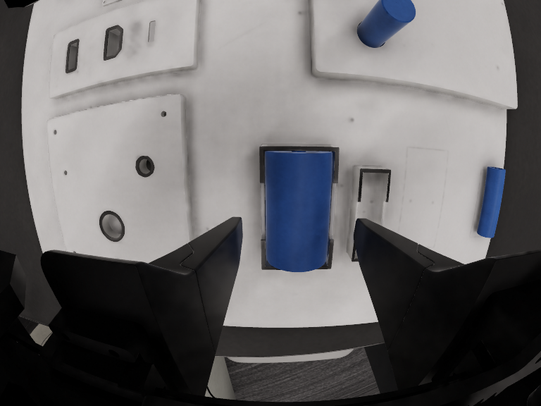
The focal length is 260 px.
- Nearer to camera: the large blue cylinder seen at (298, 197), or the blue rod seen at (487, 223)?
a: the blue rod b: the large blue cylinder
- b
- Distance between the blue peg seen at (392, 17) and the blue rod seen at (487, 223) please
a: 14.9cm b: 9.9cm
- a
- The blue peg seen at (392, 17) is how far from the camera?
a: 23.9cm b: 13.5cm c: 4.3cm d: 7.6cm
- d
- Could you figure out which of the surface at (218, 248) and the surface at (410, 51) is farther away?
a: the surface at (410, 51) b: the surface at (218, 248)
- a
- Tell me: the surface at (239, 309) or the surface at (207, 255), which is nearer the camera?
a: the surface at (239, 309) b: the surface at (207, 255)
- b
